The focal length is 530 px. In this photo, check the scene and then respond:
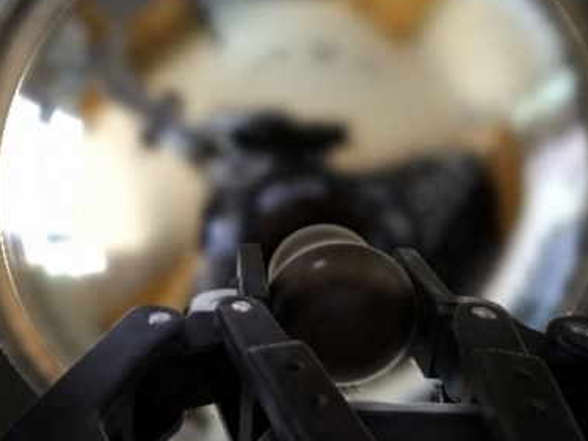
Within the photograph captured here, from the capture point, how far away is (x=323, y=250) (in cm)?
13.9

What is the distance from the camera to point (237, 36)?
0.509ft

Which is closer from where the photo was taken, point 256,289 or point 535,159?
point 256,289

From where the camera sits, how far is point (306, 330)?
0.456ft

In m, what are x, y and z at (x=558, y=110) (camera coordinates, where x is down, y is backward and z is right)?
(-0.036, -0.186, 0.086)

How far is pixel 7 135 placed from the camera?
0.18 meters

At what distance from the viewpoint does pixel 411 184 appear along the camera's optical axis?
0.546 ft

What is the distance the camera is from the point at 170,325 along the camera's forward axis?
11.0 cm

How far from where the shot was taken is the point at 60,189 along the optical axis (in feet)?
0.56

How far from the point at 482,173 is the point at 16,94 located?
0.16 m

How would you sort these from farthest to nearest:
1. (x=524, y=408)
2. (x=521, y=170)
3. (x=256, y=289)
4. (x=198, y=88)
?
(x=521, y=170), (x=198, y=88), (x=256, y=289), (x=524, y=408)

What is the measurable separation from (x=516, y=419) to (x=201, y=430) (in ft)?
0.49

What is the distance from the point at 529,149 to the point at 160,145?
0.12 metres

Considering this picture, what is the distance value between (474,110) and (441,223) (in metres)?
0.04

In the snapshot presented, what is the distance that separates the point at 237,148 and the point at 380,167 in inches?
1.70

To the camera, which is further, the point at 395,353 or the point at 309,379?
the point at 395,353

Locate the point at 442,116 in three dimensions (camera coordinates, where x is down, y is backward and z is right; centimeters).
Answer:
(-3.1, -16.5, 4.4)

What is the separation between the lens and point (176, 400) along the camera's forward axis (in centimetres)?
11.5

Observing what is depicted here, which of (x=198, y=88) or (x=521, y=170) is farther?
(x=521, y=170)

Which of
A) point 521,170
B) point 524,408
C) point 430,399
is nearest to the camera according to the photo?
point 524,408

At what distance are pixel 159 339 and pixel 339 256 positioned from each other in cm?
5.3

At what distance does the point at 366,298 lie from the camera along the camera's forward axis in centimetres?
13.8

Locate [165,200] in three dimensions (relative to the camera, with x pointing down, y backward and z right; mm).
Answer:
(-6, -161, -40)
